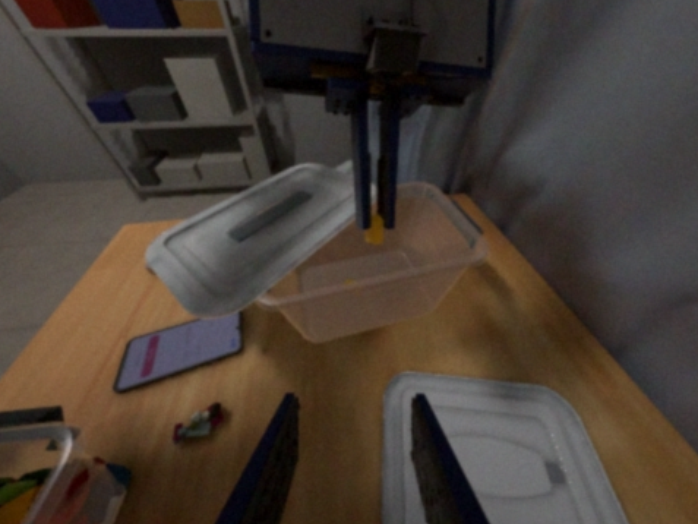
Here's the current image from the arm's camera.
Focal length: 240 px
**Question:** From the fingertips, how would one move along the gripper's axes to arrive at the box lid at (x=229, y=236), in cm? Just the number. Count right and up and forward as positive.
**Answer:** [-17.4, 8.2, 22.4]

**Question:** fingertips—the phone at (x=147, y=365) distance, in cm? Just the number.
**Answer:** 41.2

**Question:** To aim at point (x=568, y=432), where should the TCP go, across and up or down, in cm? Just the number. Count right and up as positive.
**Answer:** [26.8, -16.7]

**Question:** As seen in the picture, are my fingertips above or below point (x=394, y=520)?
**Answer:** above

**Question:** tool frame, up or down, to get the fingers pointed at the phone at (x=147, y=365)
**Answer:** down

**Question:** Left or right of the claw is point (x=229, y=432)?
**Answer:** left

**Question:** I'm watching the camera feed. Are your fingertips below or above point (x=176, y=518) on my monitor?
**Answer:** above

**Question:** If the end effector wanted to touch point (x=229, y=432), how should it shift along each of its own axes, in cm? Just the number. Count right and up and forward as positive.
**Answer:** [-16.2, -16.6, 21.0]

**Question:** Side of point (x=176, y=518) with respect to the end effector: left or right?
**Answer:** left

